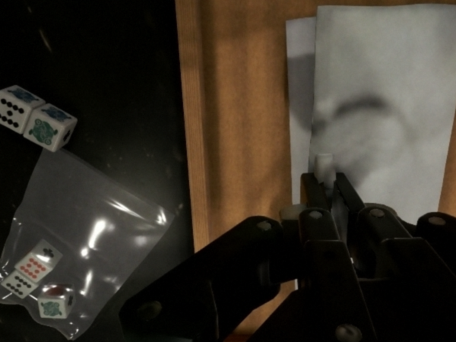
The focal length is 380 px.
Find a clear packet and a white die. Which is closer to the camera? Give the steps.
Clear packet: at (64, 249), depth ≈ 21.1 cm
White die: at (14, 107), depth ≈ 17.8 cm
Depths: 17.8 < 21.1
Closer to the camera: white die
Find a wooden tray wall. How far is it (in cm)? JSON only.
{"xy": [199, 172], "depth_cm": 18.4}
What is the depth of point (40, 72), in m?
0.19
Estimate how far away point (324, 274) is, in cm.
9.4
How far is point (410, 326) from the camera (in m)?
0.09
